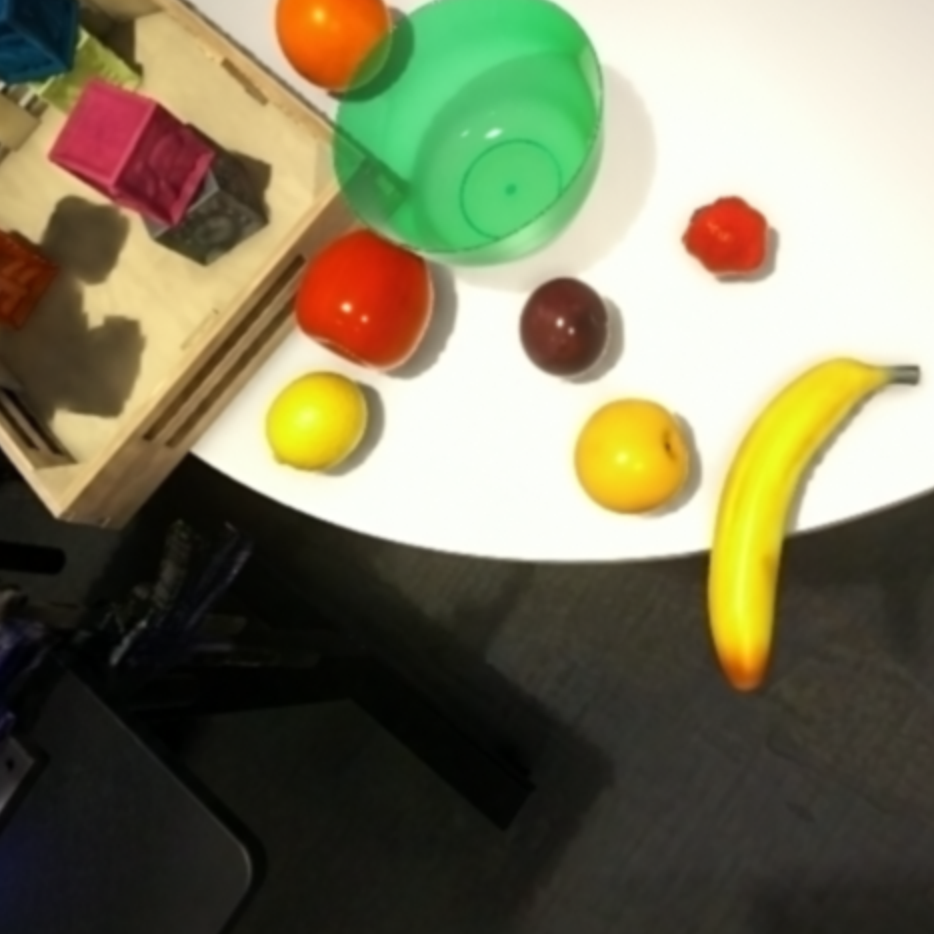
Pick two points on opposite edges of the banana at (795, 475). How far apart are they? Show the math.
Actual size ≈ 15.4 cm
Edges: (713, 635), (856, 360)
Size in pixels = √((856 - 713)² + (635 - 360)²) = 310 px
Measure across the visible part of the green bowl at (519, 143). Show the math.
Actual size ≈ 15.0 cm
Edges: (334, 128), (603, 128)
Size in pixels = 603 - 334 = 269 px
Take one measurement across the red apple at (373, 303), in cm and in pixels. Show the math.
Actual size ≈ 7.2 cm
Edges: (308, 268), (423, 330)
Size in pixels = √((423 - 308)² + (330 - 268)²) = 131 px
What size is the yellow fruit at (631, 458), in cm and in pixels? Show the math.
Actual size ≈ 5.9 cm
Edges: (631, 398), (631, 513)
Size in pixels = 513 - 398 = 115 px
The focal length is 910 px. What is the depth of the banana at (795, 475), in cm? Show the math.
Distance = focal length · actual size / size in pixels = 910 · 15.4 / 310 = 45.2 cm
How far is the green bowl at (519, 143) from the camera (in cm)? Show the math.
Distance = focal length · actual size / size in pixels = 910 · 15.0 / 269 = 50.7 cm
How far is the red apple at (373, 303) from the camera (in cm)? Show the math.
Distance = focal length · actual size / size in pixels = 910 · 7.2 / 131 = 50.0 cm
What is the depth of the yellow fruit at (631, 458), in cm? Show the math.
Distance = focal length · actual size / size in pixels = 910 · 5.9 / 115 = 46.7 cm
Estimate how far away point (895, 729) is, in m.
1.112
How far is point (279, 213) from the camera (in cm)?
59.7
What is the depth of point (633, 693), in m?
1.207
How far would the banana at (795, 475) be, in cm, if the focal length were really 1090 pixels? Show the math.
Distance = focal length · actual size / size in pixels = 1090 · 15.4 / 310 = 54.1 cm
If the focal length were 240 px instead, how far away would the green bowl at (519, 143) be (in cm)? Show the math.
Distance = focal length · actual size / size in pixels = 240 · 15.0 / 269 = 13.4 cm
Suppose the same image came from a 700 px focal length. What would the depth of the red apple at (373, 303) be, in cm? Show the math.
Distance = focal length · actual size / size in pixels = 700 · 7.2 / 131 = 38.5 cm
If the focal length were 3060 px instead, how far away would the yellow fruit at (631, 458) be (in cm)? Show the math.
Distance = focal length · actual size / size in pixels = 3060 · 5.9 / 115 = 157.0 cm
